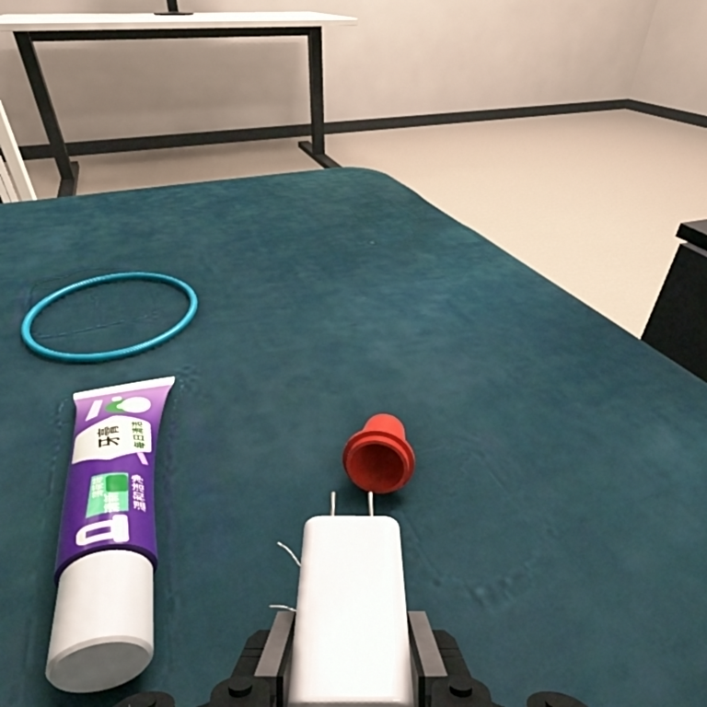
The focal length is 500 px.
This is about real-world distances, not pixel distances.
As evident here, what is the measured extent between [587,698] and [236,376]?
23.0 cm

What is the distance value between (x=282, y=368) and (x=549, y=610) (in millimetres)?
194

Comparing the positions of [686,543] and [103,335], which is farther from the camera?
[103,335]

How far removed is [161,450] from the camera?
0.853ft

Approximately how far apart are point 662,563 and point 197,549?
0.20 m

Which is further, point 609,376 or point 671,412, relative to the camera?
point 609,376

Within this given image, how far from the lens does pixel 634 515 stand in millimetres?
230

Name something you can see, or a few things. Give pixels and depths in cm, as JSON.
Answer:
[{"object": "light blue ring", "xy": [122, 353], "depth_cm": 32.2}, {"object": "white adapter", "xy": [346, 664], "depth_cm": 12.0}, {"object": "small red cup", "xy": [378, 462], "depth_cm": 25.1}]

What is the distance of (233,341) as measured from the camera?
34.0 cm

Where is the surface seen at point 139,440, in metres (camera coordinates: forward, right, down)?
(0.239, -0.102, 0.041)

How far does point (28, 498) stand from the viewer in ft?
0.77

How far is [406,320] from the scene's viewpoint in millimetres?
363

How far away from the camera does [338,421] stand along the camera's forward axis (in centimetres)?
27.9

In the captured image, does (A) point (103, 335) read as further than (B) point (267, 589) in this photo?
Yes

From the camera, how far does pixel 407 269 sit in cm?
42.9

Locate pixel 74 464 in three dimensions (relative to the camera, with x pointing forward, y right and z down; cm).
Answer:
(22.5, -12.5, 5.0)

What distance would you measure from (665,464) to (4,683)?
295mm

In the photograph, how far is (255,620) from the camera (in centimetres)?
19.1
